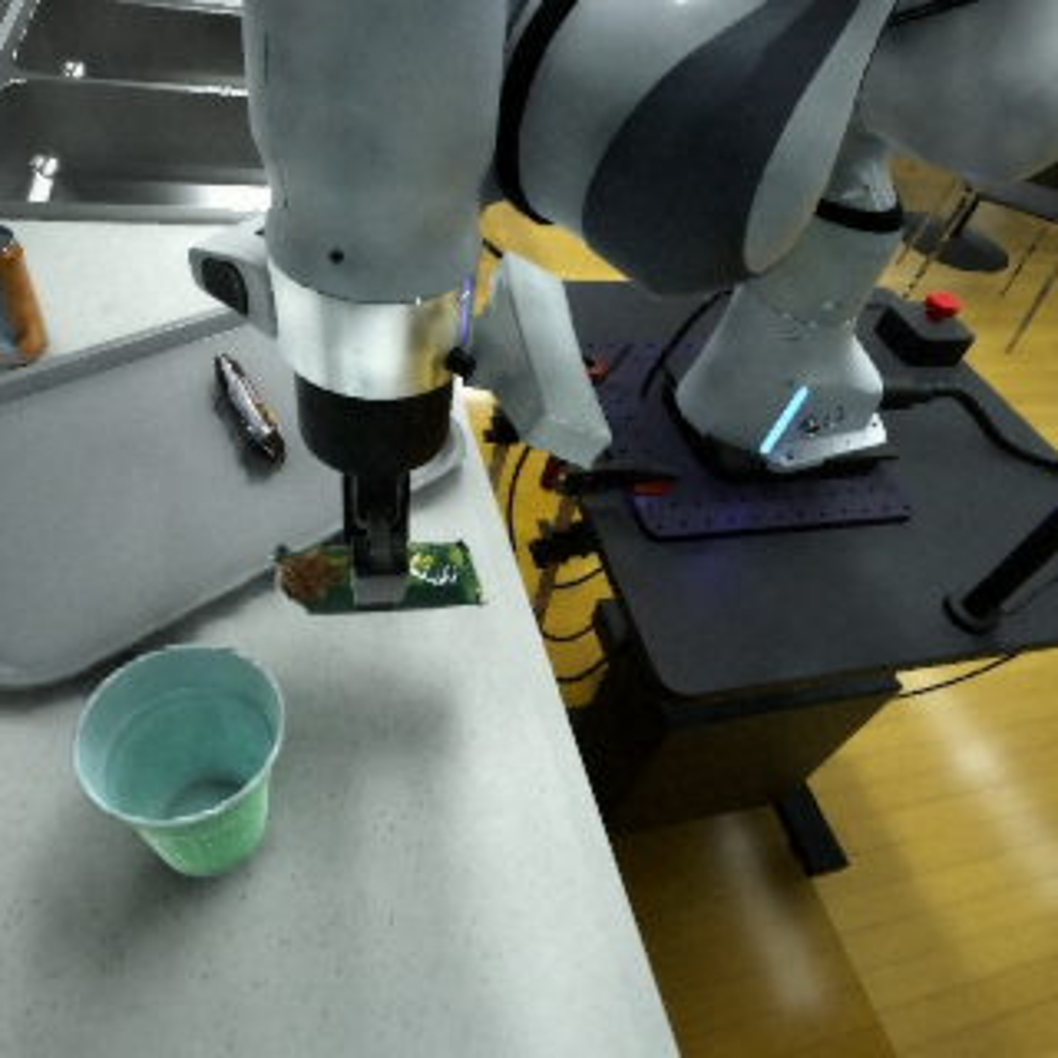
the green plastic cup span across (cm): 9.2
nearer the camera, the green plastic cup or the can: green plastic cup
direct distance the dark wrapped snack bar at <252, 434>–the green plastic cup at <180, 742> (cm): 28.0
